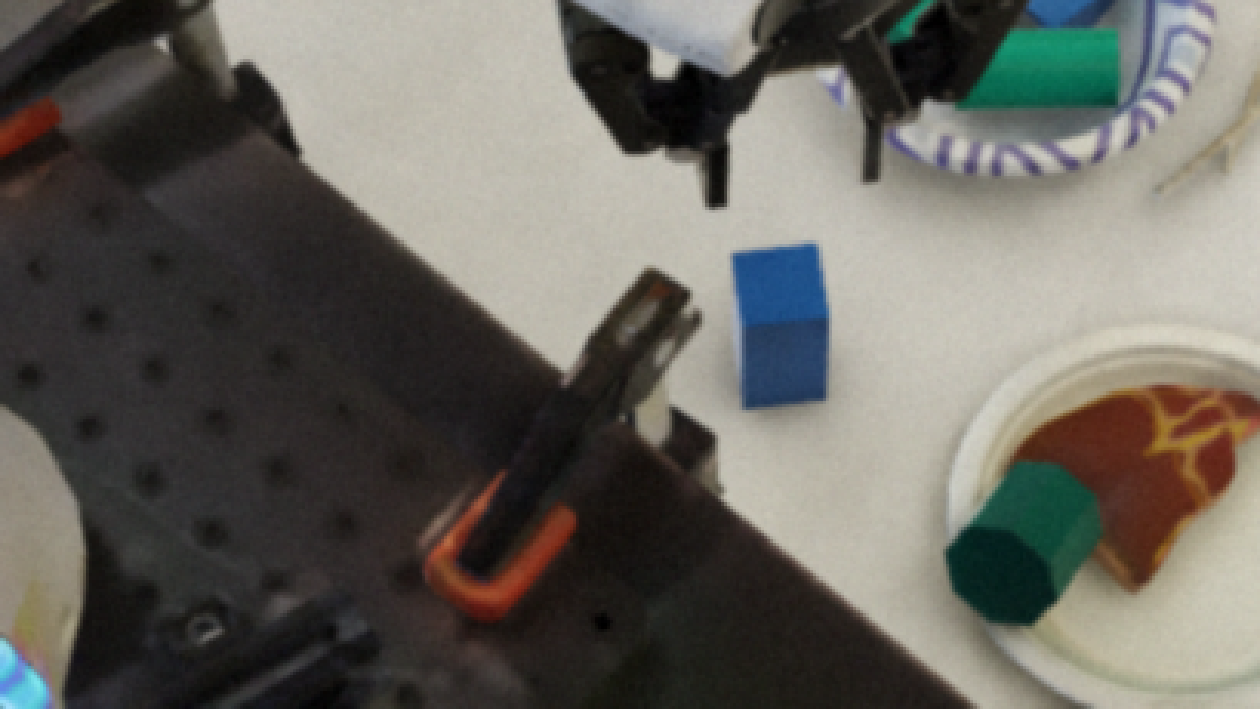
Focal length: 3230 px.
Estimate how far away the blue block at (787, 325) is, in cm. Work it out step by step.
Physical size: about 3.1 cm
Opposite edges: (733, 328), (828, 324)
Size in pixels = sqrt((828 - 733)^2 + (328 - 324)^2) = 95 px
Depth = focal length * physical size / size in pixels = 3230 * 3.1 / 95 = 105.4 cm
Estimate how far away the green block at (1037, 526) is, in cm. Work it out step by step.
Physical size: about 5.4 cm
Opposite edges: (975, 610), (1074, 478)
Size in pixels = sqrt((1074 - 975)^2 + (610 - 478)^2) = 165 px
Depth = focal length * physical size / size in pixels = 3230 * 5.4 / 165 = 105.7 cm
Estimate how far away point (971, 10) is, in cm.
95.5
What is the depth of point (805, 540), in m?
1.087
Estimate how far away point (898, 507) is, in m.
1.095
